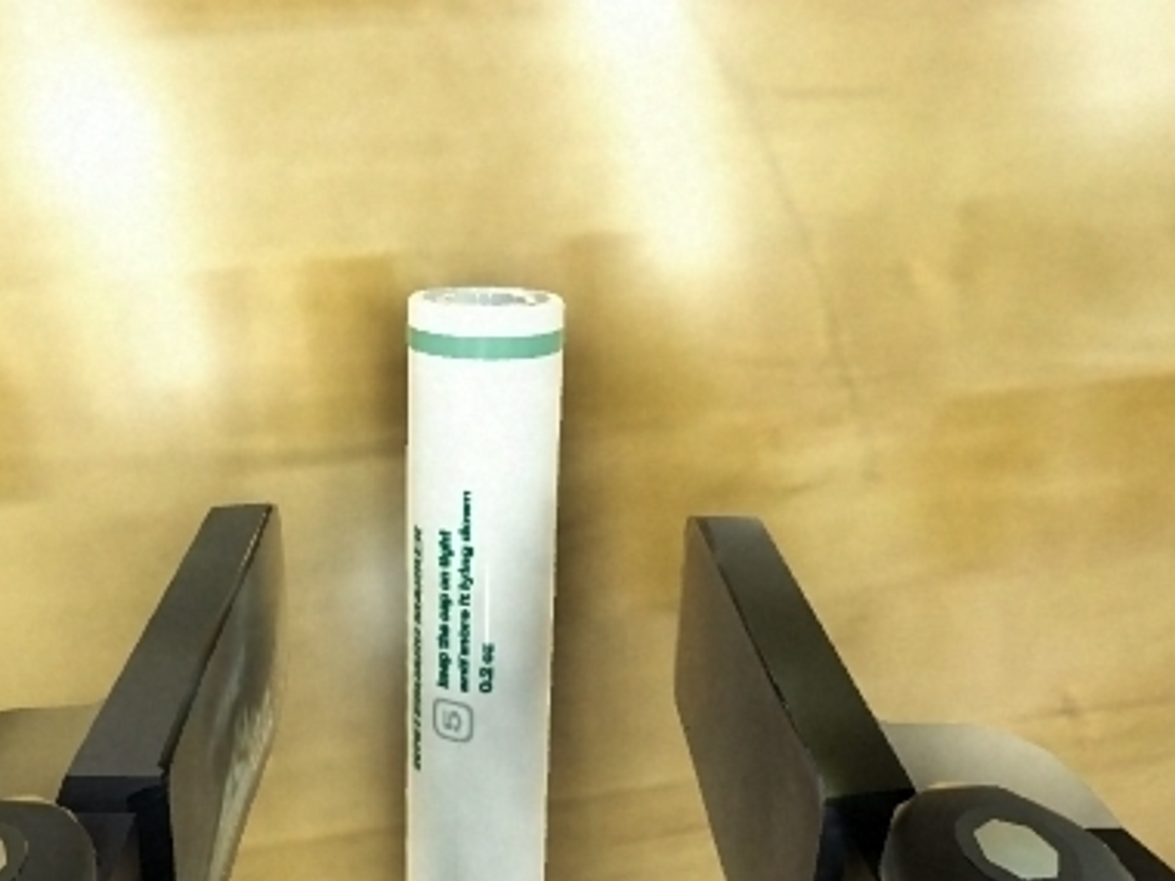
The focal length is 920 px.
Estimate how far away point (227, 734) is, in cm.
7.0
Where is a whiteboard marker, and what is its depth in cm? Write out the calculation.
Position in the image: (459, 870)
Opposite edges: (408, 661), (549, 661)
Apparent size = 549 − 408 = 141 px
Physical size ≈ 1.7 cm
Depth = focal length × physical size ÷ apparent size = 920 × 1.7 ÷ 141 = 11.1 cm
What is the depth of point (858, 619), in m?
0.13
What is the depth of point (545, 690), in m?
0.11
